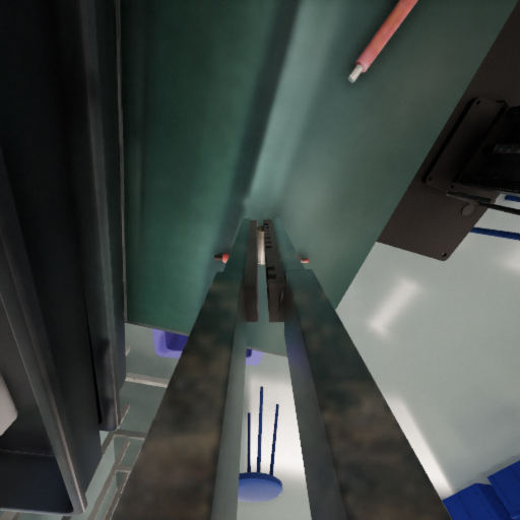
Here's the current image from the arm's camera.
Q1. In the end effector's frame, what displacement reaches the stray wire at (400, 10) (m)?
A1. right by 0.048m, up by 0.077m, forward by 0.009m

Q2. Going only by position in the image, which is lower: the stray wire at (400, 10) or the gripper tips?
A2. the gripper tips

